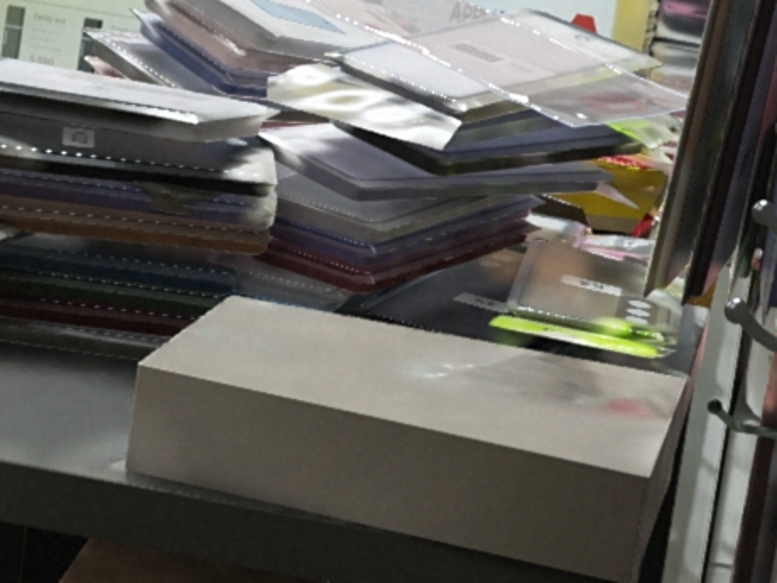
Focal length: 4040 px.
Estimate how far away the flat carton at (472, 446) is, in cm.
185.6
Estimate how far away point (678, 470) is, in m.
2.247
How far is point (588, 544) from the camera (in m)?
1.818
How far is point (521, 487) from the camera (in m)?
1.821
